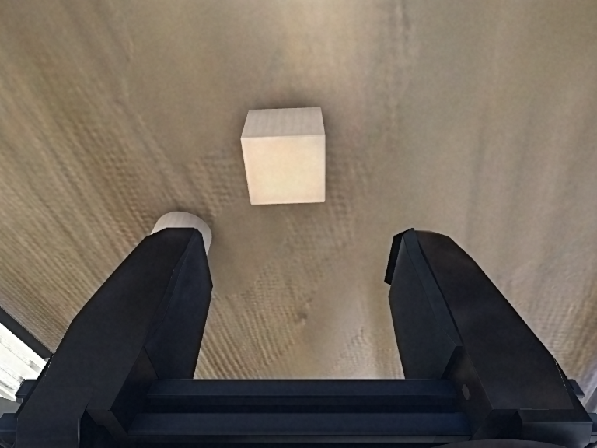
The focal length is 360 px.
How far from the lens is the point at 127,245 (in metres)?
0.194

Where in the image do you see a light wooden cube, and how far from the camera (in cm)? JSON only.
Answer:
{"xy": [287, 141], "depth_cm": 12.7}

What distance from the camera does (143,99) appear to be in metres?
0.146

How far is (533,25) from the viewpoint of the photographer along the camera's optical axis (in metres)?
0.130

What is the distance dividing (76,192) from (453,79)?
17.8 cm

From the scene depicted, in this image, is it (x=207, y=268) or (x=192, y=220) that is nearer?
(x=207, y=268)

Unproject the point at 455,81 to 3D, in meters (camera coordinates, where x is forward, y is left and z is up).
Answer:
(0.142, -0.063, 0.057)

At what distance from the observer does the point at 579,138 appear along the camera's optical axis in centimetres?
15.7

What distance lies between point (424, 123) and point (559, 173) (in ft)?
0.243

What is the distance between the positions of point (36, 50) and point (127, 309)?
4.95 inches

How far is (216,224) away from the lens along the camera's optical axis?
186 mm

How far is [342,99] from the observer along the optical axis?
0.146 m

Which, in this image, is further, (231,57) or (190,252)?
(231,57)

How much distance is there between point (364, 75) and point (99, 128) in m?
0.114

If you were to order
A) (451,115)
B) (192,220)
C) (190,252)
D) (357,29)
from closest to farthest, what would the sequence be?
(190,252) → (357,29) → (451,115) → (192,220)

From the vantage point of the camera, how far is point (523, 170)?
16.7 centimetres

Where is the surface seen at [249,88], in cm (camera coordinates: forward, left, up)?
(14.3, 2.0, 5.5)

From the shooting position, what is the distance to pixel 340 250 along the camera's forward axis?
0.197m
